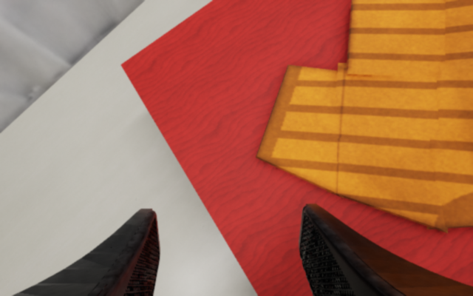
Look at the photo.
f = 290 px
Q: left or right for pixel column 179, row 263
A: Left
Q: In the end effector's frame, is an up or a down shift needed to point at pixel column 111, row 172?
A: Down
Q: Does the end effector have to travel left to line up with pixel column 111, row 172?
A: Yes
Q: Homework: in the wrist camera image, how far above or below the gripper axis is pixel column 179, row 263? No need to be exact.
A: Down: 0.18 metres
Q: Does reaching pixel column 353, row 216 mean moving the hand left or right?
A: Right
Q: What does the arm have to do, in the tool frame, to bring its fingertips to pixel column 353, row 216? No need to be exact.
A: Right: 0.11 metres, down: 0.07 metres and forward: 0.10 metres
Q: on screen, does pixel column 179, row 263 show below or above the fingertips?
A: Below
